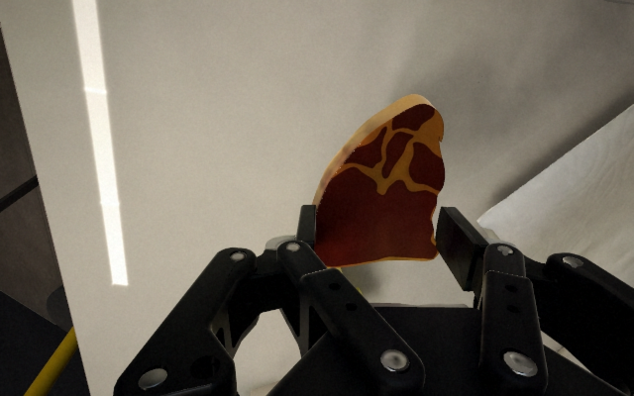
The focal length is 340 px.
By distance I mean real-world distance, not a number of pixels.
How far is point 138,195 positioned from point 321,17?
0.522ft

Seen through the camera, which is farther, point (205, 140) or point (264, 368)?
point (264, 368)

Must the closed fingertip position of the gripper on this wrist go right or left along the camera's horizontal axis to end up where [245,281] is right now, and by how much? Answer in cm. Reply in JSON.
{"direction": "left", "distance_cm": 5.2}

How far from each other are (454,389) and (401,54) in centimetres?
16.2

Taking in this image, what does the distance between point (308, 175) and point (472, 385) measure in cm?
16.1

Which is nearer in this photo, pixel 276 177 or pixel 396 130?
pixel 396 130

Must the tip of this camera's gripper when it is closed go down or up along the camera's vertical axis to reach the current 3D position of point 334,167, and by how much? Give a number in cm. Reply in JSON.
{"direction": "up", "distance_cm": 2.4}

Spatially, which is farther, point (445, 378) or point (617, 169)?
point (617, 169)

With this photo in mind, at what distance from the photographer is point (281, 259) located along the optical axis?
11.3 cm

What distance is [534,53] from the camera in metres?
0.182

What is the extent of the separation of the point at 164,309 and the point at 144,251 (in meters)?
0.061

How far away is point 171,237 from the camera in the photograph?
0.800 feet

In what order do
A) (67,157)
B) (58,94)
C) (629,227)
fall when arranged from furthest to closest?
1. (629,227)
2. (67,157)
3. (58,94)

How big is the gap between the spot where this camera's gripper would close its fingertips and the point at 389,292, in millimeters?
128

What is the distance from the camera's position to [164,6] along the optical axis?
169 millimetres

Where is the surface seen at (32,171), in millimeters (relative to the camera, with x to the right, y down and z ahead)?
(-974, -90, 1169)

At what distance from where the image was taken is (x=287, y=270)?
10.9 cm

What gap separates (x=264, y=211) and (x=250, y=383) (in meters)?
0.207

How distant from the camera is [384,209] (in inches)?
6.09

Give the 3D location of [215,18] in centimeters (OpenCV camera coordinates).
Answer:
(-5.1, -9.1, 17.2)

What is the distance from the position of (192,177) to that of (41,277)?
1.647m

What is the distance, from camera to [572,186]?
19.6 centimetres

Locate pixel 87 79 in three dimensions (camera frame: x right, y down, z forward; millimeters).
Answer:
(-126, -65, 187)

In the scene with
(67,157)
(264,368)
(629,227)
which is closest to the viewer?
(67,157)

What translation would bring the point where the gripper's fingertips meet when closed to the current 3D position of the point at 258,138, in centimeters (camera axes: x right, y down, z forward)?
(-6.4, -4.7, 3.6)

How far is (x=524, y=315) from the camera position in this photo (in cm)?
8.4

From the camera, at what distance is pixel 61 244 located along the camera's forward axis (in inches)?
9.69
